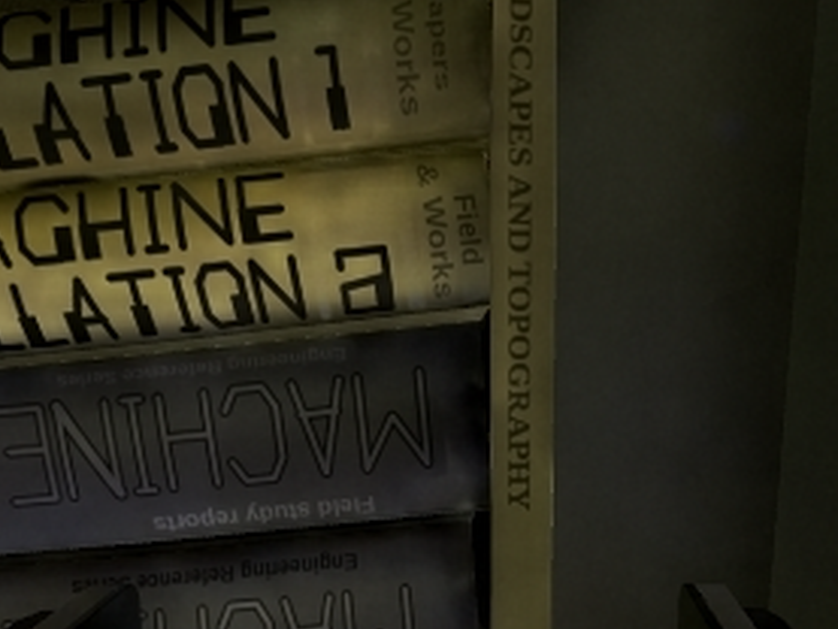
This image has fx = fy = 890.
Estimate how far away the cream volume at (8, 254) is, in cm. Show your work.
Actual size ≈ 2.9 cm
Endpoints: (3, 194), (19, 356)
Size in the image = √((19 - 3)² + (356 - 194)²) = 163 px
Depth = focal length · actual size / size in the image = 890 · 2.9 / 163 = 15.8 cm
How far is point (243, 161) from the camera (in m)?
0.154
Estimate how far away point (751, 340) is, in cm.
32.2
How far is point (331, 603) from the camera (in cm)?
16.5
